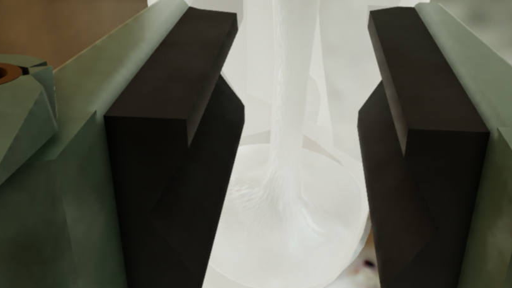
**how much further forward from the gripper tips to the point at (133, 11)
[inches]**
about 1.4 in

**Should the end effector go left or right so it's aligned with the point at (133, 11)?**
left

